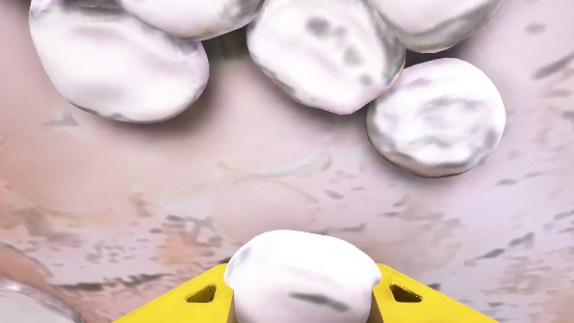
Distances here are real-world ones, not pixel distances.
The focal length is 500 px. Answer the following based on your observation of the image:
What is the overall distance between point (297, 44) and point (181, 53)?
0.02 meters

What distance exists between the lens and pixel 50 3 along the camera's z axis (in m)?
0.09

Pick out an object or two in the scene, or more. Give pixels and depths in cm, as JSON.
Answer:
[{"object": "white dough ball", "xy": [307, 300], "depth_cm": 9.5}, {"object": "small dough ball", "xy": [417, 132], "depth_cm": 11.2}]

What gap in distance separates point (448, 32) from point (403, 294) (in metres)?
0.05

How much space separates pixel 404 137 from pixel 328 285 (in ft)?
0.13

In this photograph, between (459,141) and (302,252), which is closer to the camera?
(302,252)

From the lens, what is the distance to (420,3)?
89 mm

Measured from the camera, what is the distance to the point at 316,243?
9.5 centimetres

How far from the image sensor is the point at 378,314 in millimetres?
93

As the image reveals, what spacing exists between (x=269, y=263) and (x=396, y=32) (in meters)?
0.05

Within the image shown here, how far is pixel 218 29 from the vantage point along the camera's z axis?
3.72 inches

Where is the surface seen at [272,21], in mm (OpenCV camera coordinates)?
(-3, -26, 94)

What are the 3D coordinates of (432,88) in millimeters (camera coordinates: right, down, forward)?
(30, -15, 104)

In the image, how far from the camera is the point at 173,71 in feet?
0.33

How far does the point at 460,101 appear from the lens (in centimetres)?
10.8

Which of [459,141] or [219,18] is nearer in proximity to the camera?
[219,18]

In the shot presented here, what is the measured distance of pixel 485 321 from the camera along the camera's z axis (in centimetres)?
8.9
